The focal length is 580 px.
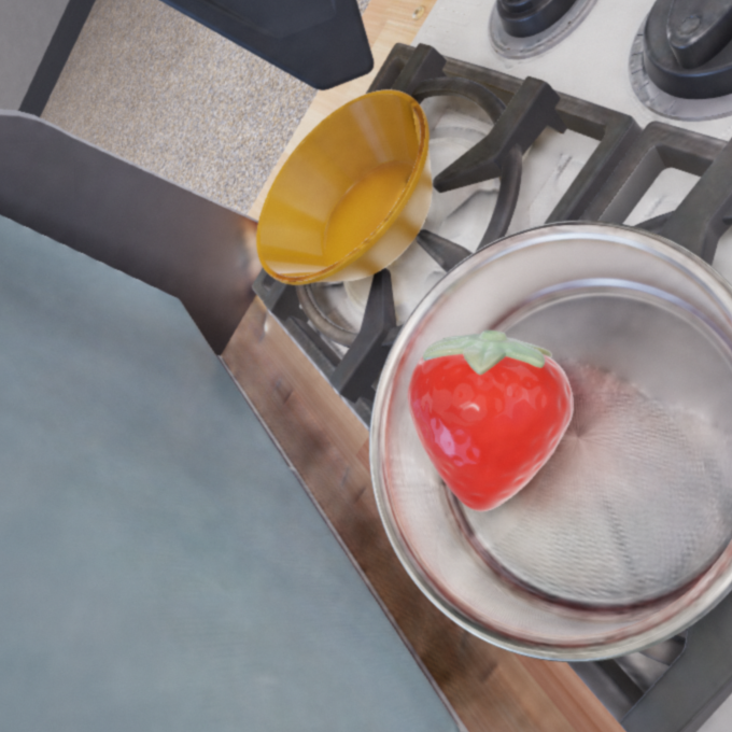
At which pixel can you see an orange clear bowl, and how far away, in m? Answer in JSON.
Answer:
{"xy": [370, 145], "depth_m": 0.230}

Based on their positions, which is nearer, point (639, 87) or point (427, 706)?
point (427, 706)

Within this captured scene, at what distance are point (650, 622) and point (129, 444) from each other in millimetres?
127

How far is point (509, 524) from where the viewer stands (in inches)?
6.23

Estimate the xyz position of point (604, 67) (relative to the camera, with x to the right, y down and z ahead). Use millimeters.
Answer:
(83, -104, 197)

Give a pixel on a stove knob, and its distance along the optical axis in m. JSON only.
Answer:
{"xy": [525, 3], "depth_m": 0.211}

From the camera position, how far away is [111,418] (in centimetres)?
15.9

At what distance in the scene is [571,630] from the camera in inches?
4.93

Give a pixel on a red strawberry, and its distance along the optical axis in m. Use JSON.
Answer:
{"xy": [468, 431], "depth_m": 0.128}

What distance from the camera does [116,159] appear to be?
0.255m

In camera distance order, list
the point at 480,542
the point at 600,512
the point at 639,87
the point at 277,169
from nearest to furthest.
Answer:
1. the point at 600,512
2. the point at 480,542
3. the point at 639,87
4. the point at 277,169

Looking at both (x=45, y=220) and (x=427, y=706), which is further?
(x=45, y=220)

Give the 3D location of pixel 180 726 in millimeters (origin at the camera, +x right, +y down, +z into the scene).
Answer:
(-30, 58, 95)

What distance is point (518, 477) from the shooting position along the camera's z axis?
0.446 feet

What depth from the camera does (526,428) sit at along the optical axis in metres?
0.128

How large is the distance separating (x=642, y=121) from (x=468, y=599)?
6.14 inches

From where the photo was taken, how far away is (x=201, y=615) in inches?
4.66

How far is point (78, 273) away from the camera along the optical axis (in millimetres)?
233

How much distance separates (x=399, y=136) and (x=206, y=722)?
0.194m

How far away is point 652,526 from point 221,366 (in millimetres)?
174
